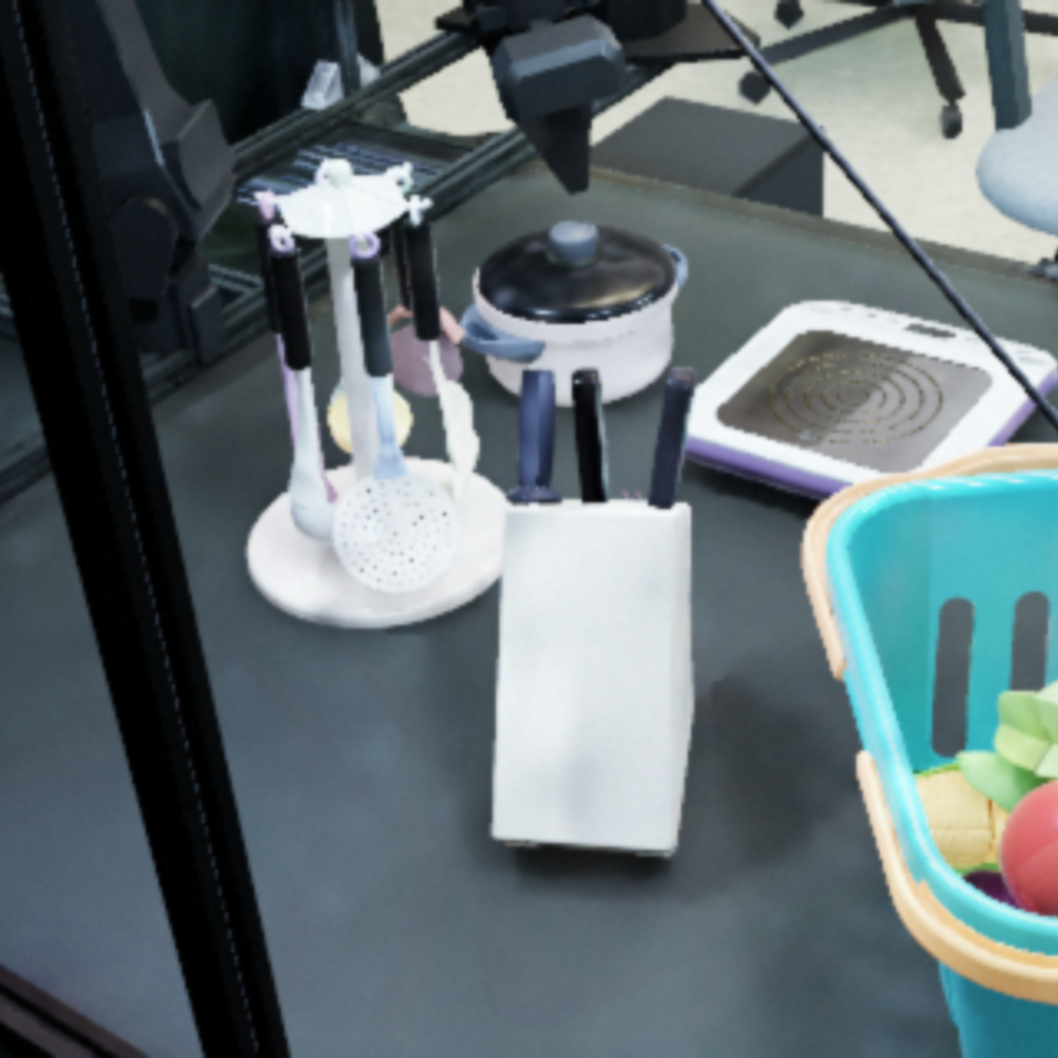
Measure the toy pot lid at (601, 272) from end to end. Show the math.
Real size ≈ 11.1 cm
Edge pixels: (480, 272), (677, 272)
Size in the image = 677 - 480 = 197 px
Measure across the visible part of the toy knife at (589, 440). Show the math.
Real size ≈ 5.5 cm
Edge pixels: (584, 367), (595, 505)
Size in the image = √((595 - 584)² + (505 - 367)²) = 138 px
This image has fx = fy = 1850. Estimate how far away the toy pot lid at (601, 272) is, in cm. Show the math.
Depth = focal length × real size / size in the image = 1850 × 11.1 / 197 = 104.2 cm
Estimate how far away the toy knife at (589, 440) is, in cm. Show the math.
Depth = focal length × real size / size in the image = 1850 × 5.5 / 138 = 73.7 cm
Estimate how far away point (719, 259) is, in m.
1.18
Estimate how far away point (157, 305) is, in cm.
108.4
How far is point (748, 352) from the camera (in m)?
1.01
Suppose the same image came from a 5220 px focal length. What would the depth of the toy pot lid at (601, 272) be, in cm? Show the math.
Depth = focal length × real size / size in the image = 5220 × 11.1 / 197 = 294.1 cm
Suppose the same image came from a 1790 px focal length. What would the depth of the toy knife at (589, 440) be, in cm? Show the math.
Depth = focal length × real size / size in the image = 1790 × 5.5 / 138 = 71.3 cm
